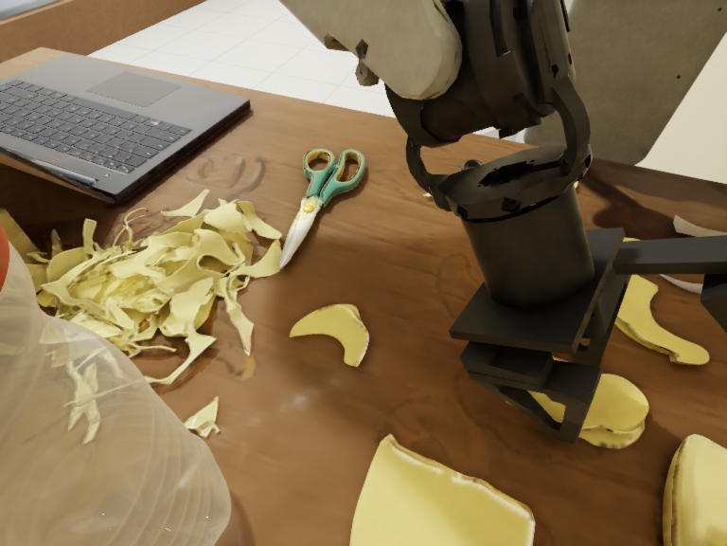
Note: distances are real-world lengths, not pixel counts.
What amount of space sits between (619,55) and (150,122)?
0.61 m

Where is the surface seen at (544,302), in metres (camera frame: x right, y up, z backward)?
(0.093, -0.015, -0.202)

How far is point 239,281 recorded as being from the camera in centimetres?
33.8

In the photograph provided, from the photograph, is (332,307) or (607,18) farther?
(607,18)

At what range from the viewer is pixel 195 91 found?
0.54 metres

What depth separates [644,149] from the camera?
0.59 metres

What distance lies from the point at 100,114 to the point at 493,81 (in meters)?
0.53

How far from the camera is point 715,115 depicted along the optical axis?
110.1cm

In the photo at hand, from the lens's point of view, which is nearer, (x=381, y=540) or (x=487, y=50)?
(x=487, y=50)

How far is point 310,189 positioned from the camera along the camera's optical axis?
0.41m

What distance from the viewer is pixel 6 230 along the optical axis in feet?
1.05

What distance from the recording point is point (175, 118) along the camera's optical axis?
492 mm

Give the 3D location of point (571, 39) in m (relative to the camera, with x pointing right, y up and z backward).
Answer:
(0.275, 0.308, -0.522)

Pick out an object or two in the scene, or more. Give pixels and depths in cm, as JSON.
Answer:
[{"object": "yellow crescent cutout", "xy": [325, 319], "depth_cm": 31.5}, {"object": "green handled scissors", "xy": [298, 235], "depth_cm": 36.9}, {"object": "grey laptop", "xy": [108, 111], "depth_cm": 49.8}]

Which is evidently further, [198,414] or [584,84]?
[584,84]

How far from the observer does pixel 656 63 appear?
51.5 cm

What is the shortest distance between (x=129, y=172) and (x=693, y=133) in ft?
4.92

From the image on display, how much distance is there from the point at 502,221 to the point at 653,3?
50.2cm
